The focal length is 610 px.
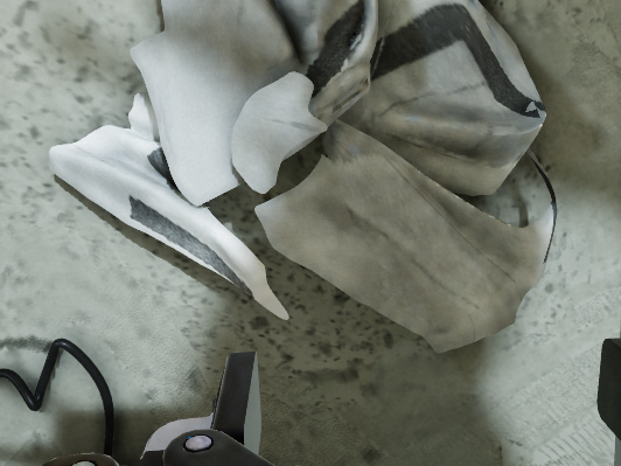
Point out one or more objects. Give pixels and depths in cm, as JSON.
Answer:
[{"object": "striped cloth", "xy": [399, 129], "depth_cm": 27.4}, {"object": "black power cord", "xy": [81, 356], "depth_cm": 32.9}]

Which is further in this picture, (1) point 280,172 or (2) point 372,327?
(2) point 372,327

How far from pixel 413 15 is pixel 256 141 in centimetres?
9.4

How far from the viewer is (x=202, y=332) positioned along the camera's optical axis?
1.097 feet

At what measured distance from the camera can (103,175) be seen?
277 mm

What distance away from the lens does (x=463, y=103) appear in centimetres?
27.4

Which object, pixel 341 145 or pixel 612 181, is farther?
pixel 612 181

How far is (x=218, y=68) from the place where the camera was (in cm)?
24.7

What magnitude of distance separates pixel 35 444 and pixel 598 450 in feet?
1.077

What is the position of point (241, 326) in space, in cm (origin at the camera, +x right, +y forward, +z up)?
(-3.8, 33.3, -5.1)

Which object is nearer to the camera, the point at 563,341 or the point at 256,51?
the point at 256,51

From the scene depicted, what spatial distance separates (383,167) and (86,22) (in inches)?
5.99

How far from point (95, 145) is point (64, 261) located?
7.3 cm

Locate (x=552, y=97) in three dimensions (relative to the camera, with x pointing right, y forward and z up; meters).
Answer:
(0.116, 0.292, 0.065)

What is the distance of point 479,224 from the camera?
10.70 inches

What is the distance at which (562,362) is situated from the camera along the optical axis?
33.8cm

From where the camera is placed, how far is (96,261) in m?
0.322

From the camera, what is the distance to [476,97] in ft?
0.896
